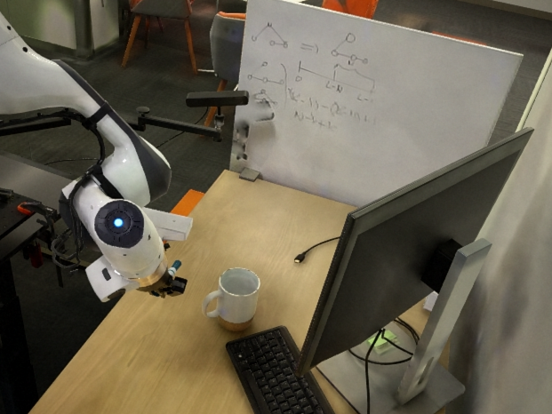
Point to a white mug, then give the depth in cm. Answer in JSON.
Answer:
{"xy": [232, 296], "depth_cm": 114.1}

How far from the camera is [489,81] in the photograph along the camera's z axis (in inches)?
55.35

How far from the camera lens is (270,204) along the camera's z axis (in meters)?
1.623

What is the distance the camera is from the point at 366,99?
1527 millimetres

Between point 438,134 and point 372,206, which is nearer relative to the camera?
point 372,206

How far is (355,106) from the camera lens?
1548 mm

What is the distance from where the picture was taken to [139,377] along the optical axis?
42.53 inches

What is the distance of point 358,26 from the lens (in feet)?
4.697

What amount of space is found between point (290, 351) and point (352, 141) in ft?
2.286

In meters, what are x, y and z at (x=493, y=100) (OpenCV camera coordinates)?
(0.563, -0.275, 1.428)

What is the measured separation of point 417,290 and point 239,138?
879mm

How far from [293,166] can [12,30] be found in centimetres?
105.0

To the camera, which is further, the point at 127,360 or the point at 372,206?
the point at 127,360

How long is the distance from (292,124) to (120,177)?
0.867 meters

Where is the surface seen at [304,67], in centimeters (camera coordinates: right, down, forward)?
(7.9, -38.9, 153.3)

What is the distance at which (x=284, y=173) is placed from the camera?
1.734 metres

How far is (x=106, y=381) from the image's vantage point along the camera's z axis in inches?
41.80

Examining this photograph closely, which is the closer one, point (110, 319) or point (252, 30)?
point (110, 319)
